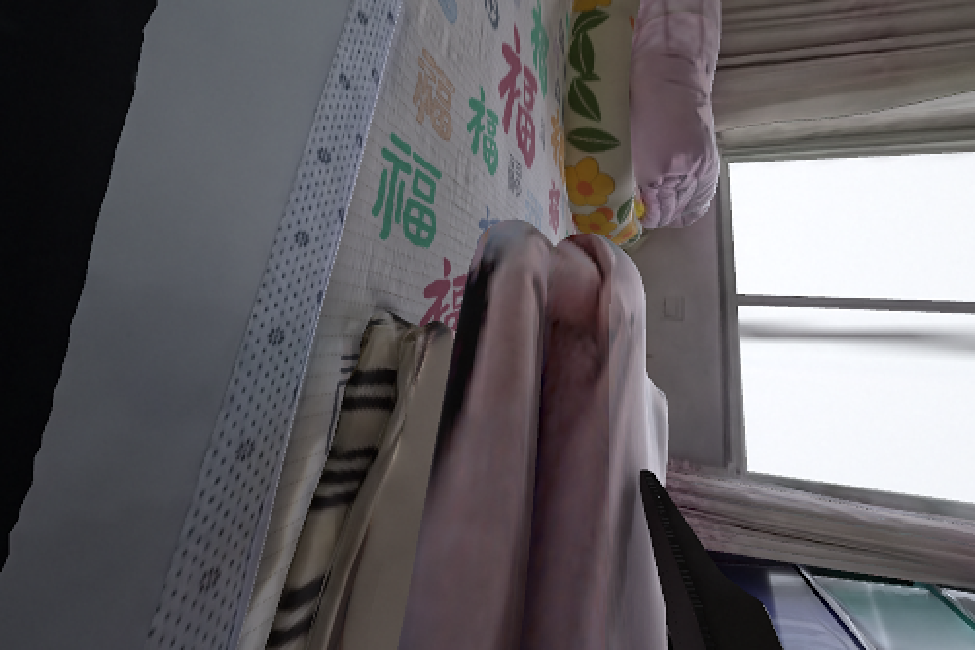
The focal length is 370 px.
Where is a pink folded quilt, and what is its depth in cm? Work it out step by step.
Pixel: (691, 176)
Opposite edges: (629, 90), (711, 90)
Apparent size = 711 - 629 = 82 px
Actual size ≈ 21.4 cm
Depth = focal length · actual size / apparent size = 370 · 21.4 / 82 = 96.6 cm
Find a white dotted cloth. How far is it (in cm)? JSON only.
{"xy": [209, 588], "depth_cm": 17.0}
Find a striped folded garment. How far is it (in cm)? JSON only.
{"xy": [308, 596], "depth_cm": 22.5}
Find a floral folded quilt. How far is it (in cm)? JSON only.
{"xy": [590, 47], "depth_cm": 98.4}
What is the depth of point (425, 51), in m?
0.344
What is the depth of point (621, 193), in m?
0.956
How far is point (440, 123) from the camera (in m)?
0.368
